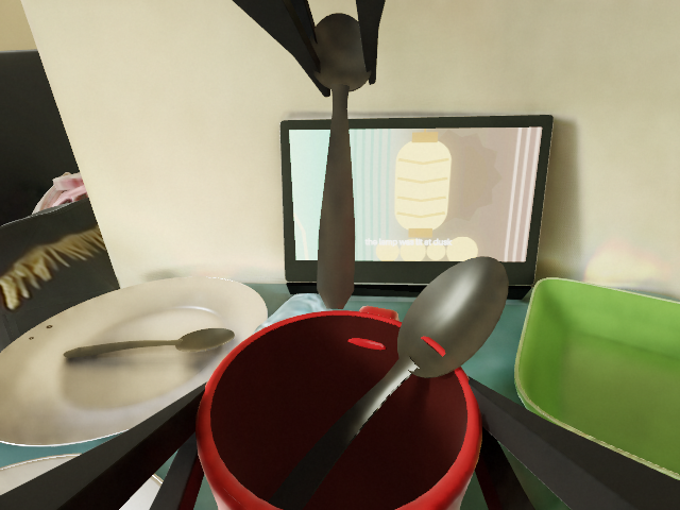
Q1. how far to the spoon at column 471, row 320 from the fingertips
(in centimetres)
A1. About 5.5 centimetres.

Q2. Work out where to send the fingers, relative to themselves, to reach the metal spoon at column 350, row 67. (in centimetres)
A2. I'd say 0.8 centimetres to the right, 12.2 centimetres up and 9.5 centimetres forward.

